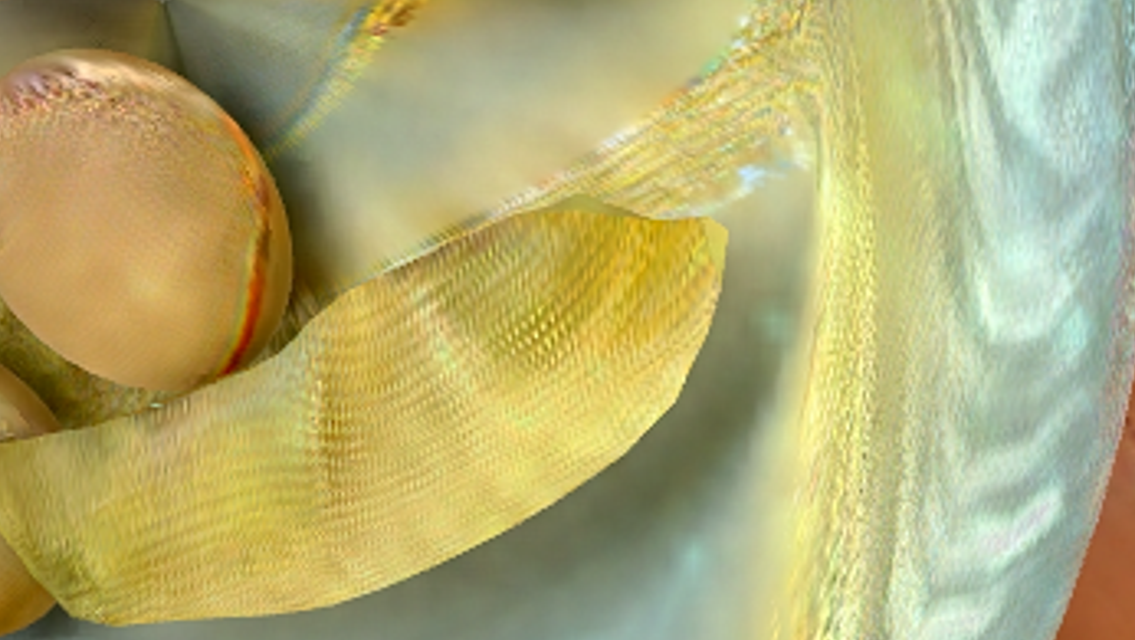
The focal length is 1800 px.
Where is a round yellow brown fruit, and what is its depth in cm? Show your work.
Pixel: (185, 244)
Endpoints: (134, 56), (134, 387)
Apparent size = 387 - 56 = 331 px
Real size: about 5.2 cm
Depth = focal length * real size / apparent size = 1800 * 5.2 / 331 = 28.3 cm
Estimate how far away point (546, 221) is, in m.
0.245
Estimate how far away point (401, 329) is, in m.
0.251
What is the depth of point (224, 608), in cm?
27.3
